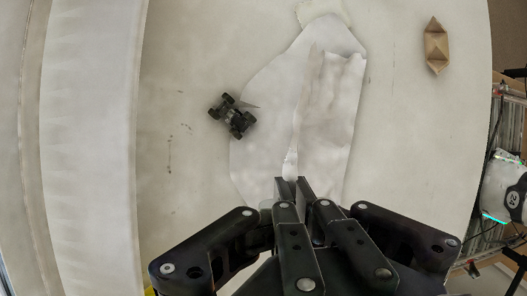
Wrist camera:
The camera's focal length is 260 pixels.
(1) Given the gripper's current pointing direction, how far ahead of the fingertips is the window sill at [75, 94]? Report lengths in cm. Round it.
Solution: Roughly 1 cm.
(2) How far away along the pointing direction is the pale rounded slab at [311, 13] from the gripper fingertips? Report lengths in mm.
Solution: Roughly 93 mm.
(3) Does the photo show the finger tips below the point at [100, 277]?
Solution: No.
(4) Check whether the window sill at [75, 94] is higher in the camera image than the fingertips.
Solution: Yes.
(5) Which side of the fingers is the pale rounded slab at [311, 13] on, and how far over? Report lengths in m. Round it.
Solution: 0.04 m right.
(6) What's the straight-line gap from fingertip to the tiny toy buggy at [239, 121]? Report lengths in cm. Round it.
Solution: Roughly 8 cm.
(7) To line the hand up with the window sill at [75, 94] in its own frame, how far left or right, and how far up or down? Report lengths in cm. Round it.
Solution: 15 cm left, 7 cm up.
